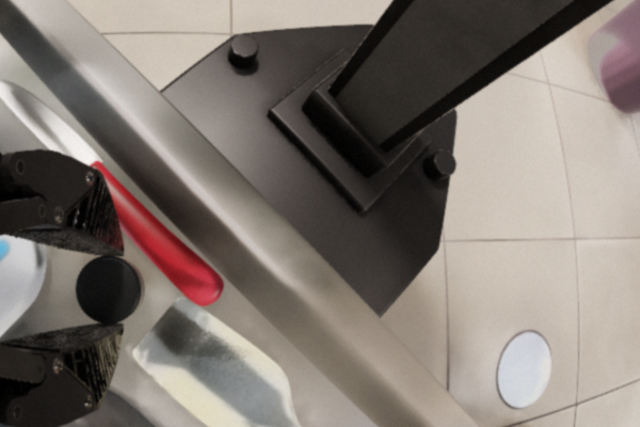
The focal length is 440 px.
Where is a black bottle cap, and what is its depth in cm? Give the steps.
Pixel: (98, 281)
Endpoints: (110, 256), (110, 323)
Size in pixels = 323 - 256 = 67 px
True size ≈ 2.9 cm
Distance from the camera = focal length · true size / size in pixels = 440 · 2.9 / 67 = 19.0 cm
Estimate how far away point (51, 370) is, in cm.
11.7
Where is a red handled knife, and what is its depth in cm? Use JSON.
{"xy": [25, 103], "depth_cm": 20.9}
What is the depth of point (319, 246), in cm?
77.0
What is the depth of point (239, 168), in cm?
76.3
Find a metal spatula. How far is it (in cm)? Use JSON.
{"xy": [253, 402], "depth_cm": 21.2}
